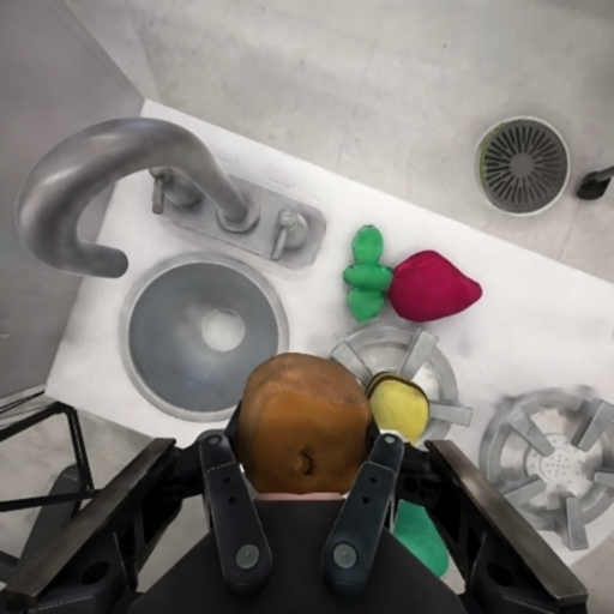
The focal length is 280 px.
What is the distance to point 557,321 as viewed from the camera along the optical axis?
0.875 feet

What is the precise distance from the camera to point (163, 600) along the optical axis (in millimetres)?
68

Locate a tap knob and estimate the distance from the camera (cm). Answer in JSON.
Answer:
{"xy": [288, 238], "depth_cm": 22.4}

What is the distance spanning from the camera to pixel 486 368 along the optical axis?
0.269 m

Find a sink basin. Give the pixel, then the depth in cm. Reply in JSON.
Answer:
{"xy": [199, 343], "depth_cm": 33.0}

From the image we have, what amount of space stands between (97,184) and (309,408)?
12.8 centimetres

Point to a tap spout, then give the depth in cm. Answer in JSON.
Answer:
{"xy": [85, 161], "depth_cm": 10.4}

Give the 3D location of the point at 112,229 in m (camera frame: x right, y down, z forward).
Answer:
(-0.186, -0.074, 0.267)

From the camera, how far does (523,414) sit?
0.801 feet

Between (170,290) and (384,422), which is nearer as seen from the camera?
(384,422)

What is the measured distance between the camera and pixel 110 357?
273 millimetres

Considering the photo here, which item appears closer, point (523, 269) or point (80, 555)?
point (80, 555)

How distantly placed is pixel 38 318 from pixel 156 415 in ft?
0.431

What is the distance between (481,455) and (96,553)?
1.003 feet

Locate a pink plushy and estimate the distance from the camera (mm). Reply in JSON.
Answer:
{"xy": [427, 274], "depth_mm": 225}

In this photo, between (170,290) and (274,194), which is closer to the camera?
(274,194)

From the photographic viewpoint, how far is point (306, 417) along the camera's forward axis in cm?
12.8

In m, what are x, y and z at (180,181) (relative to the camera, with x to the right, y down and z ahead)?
(-0.099, -0.098, 0.219)

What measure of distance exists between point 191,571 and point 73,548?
3.2cm

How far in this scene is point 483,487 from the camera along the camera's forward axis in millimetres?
96

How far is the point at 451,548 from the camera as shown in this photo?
10.5 centimetres
